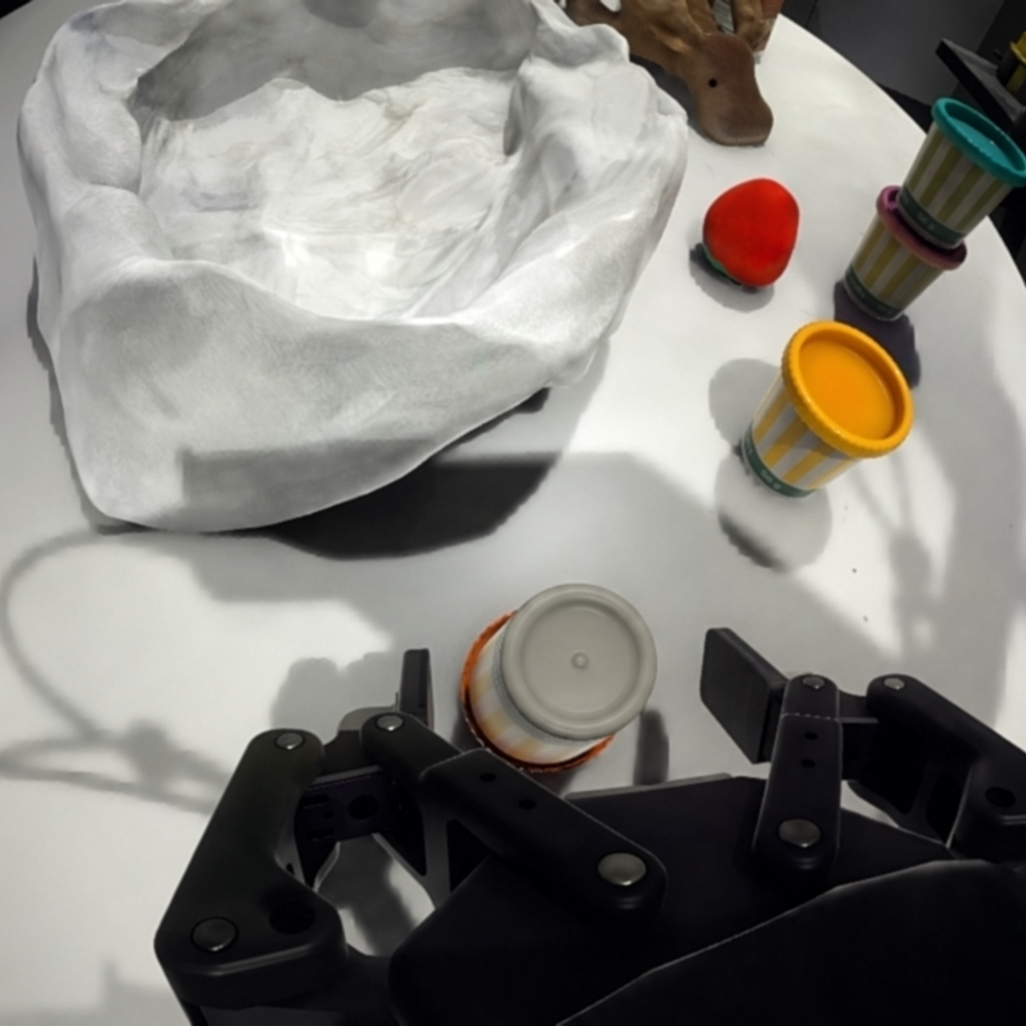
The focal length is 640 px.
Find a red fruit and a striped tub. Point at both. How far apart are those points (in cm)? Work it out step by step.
Red fruit: at (744, 215), depth ≈ 23.5 cm
Striped tub: at (588, 636), depth ≈ 14.8 cm
Gap in the image plane ≈ 17.7 cm
Depth gap = 23.5 - 14.8 = 8.7 cm
Total distance = √(gap in the image plane² + depth gap²) = √(17.7² + 8.7²) = 19.7 cm
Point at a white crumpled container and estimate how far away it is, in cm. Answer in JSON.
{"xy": [222, 250], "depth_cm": 24.8}
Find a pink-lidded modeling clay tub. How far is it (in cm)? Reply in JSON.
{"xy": [902, 274], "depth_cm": 23.8}
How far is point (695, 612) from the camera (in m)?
0.208
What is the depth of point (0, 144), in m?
0.304
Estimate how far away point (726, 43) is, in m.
0.281
